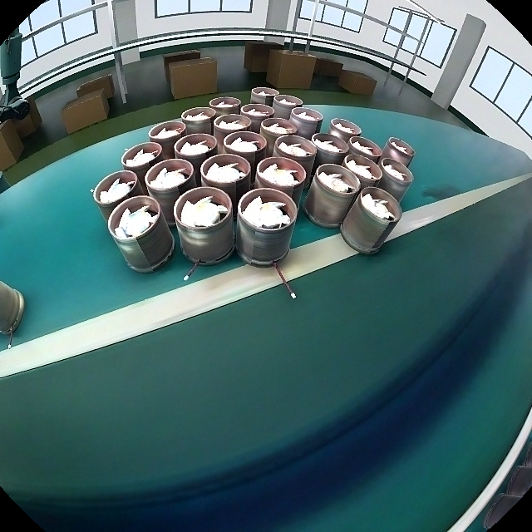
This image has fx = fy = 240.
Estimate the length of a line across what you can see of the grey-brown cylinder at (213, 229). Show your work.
Physical size ≈ 5.5 cm
Endpoints: (179, 235), (233, 227)
Size in the image = sqrt((233 - 179)^2 + (235 - 227)^2) = 55 px
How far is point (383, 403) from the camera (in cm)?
19.7
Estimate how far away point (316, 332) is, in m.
0.23
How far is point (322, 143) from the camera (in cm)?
32.2
